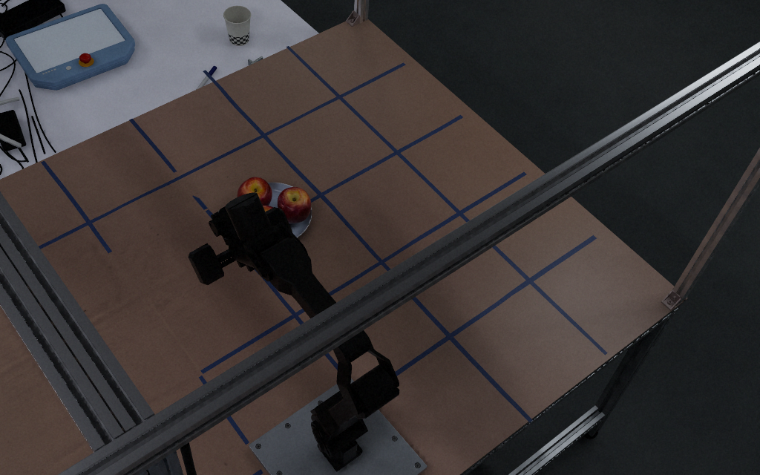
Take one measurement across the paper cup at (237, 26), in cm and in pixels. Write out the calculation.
Physical span ≈ 11.2 cm
Opposite edges: (237, 5), (237, 45)
Span in the image = 45 - 5 = 40 px
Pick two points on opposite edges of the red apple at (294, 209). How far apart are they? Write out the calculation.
Physical span ≈ 8.3 cm
Opposite edges: (294, 187), (294, 223)
Span in the image = 223 - 187 = 36 px
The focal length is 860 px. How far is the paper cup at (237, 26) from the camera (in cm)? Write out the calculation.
Distance = focal length * physical span / span in the image = 860 * 11.2 / 40 = 240.8 cm
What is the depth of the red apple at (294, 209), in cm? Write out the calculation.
Distance = focal length * physical span / span in the image = 860 * 8.3 / 36 = 198.3 cm
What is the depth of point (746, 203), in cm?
167.7
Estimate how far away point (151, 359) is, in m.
1.78
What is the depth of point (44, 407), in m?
1.71
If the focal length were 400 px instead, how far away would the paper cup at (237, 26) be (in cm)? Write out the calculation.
Distance = focal length * physical span / span in the image = 400 * 11.2 / 40 = 112.0 cm
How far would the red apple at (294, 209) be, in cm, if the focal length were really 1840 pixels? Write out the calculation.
Distance = focal length * physical span / span in the image = 1840 * 8.3 / 36 = 424.2 cm
